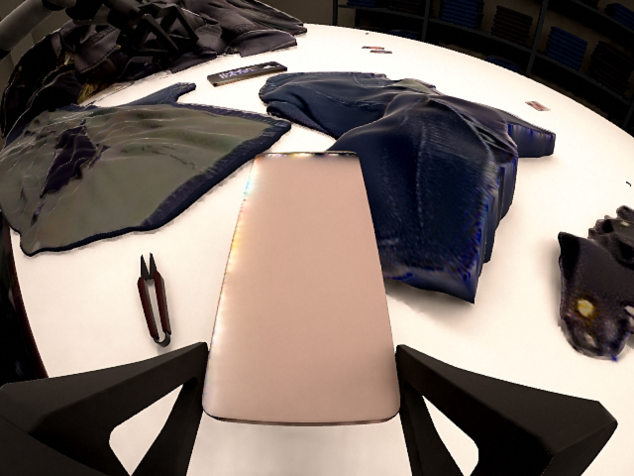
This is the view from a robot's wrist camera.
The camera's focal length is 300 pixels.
Input: Tell me if the small dark red snips at (147, 309) is nearer to the camera than 400mm.
A. No
B. Yes
Output: B. Yes
Input: Distance from camera: which is greater, point (329, 377) or the blue denim garment at (430, 199)?
A. the blue denim garment at (430, 199)
B. point (329, 377)
Output: A. the blue denim garment at (430, 199)
Input: Guess how far the grey-green garment at (147, 162) is from the lens.
A. 305mm
B. 147mm
Output: A. 305mm
